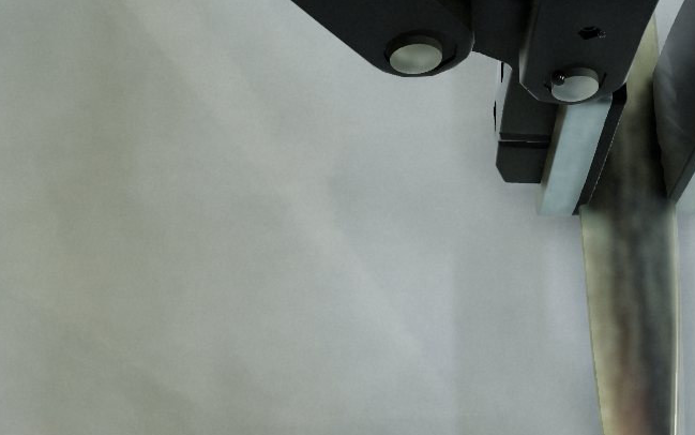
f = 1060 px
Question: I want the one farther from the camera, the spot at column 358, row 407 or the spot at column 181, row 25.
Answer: The spot at column 181, row 25.

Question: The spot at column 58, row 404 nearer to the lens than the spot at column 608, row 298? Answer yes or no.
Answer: No.

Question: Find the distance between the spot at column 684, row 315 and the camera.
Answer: 17.0 centimetres.

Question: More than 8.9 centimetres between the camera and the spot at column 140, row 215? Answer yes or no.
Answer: Yes.

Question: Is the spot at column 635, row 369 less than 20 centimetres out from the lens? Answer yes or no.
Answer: Yes.

